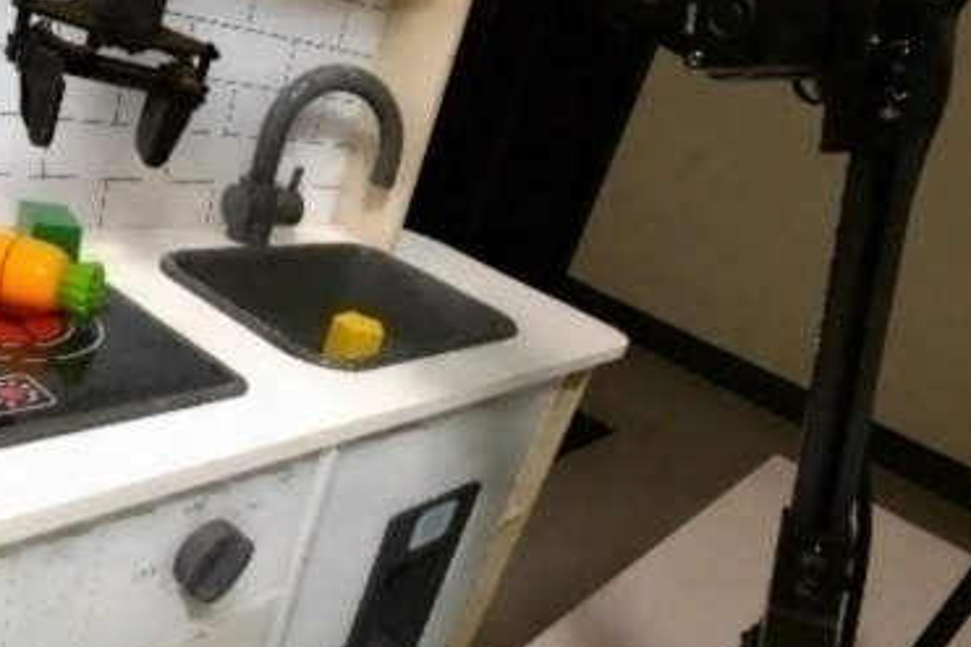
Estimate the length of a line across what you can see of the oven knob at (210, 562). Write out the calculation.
Physical size ≈ 3.8 cm
Edge pixels: (184, 589), (242, 531)
Size in pixels = sqrt((242 - 184)^2 + (589 - 531)^2) = 82 px
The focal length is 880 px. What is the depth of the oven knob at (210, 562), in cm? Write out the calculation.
Depth = focal length * physical size / size in pixels = 880 * 3.8 / 82 = 40.8 cm
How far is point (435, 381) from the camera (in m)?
0.542
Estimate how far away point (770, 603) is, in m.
0.339
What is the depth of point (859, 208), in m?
0.290
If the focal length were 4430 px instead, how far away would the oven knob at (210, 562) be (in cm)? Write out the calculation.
Depth = focal length * physical size / size in pixels = 4430 * 3.8 / 82 = 205.3 cm
